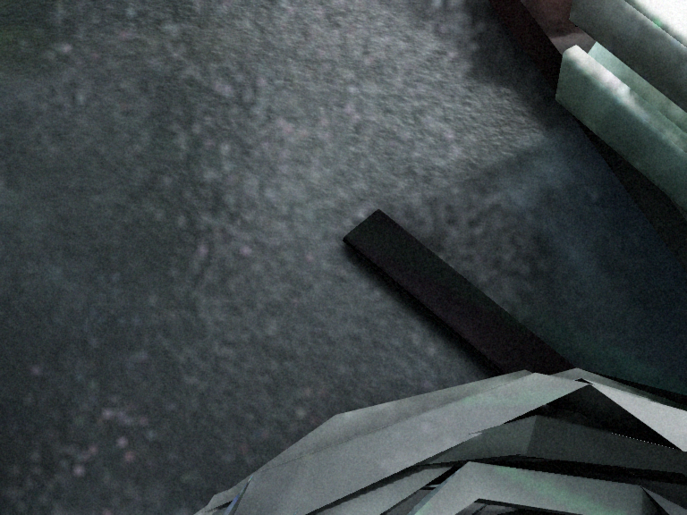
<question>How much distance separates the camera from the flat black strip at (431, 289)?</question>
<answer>285mm.</answer>
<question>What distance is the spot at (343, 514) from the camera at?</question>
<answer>Looks like 208mm.</answer>
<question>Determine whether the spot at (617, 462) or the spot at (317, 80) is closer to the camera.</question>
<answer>The spot at (617, 462) sits closer.</answer>
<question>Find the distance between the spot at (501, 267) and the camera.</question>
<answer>292mm.</answer>
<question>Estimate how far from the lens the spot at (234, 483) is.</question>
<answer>It's about 256mm away.</answer>
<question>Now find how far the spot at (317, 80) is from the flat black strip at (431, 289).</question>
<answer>I'd say 75mm.</answer>
